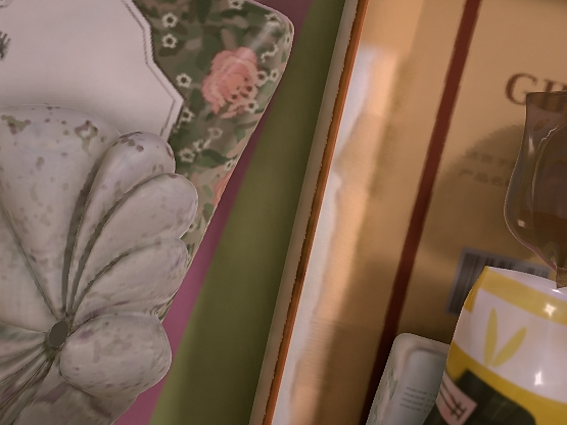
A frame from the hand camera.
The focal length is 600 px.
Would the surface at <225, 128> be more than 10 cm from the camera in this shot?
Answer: Yes
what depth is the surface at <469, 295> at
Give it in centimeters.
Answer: About 18.8 cm from the camera.
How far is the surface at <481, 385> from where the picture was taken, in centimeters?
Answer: About 17.8 cm from the camera.
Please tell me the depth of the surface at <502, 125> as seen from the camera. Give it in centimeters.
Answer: 21.4 cm, roughly.
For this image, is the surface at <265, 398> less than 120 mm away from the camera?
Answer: No
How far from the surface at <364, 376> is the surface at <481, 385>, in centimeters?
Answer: It comes to 5.7 cm.
